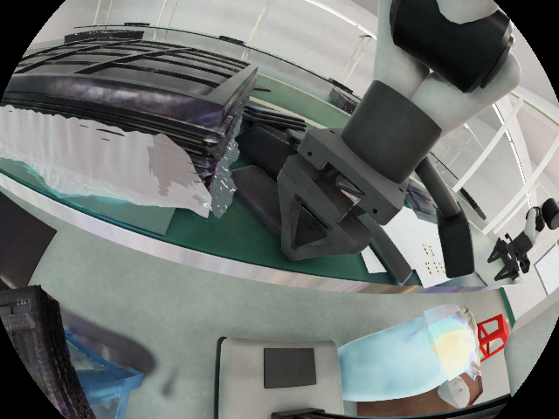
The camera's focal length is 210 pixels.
distance from camera to the black tray at (90, 89)?

About 83 mm from the camera.

Looking at this photo, what's the depth of the plastic wrap at (121, 164)?

Roughly 123 mm from the viewpoint.

So how far away from us is the blue plastic stool at (125, 382) in this picture?

I'd say 337 mm.

